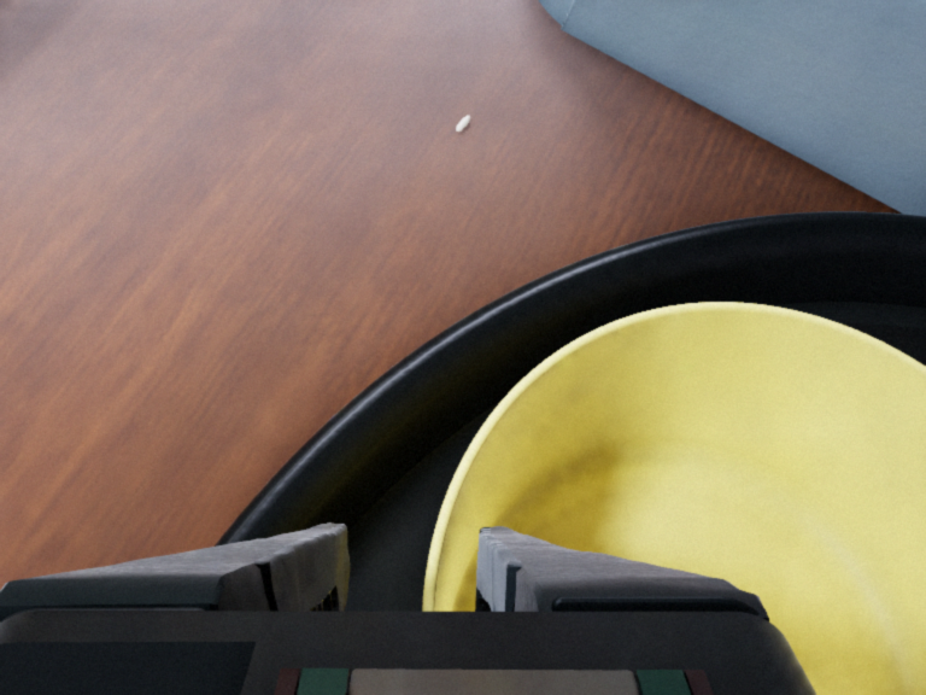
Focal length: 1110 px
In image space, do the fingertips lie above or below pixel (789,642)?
above
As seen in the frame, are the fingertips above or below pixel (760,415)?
below
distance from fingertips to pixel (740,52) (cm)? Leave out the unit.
15.7
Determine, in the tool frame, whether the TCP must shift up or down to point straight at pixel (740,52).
up
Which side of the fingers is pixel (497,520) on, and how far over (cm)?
right: 1.4
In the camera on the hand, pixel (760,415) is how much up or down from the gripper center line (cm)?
up: 0.8
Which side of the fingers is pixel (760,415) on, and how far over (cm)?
right: 6.6
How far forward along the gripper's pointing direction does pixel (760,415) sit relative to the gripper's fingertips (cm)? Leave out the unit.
4.6
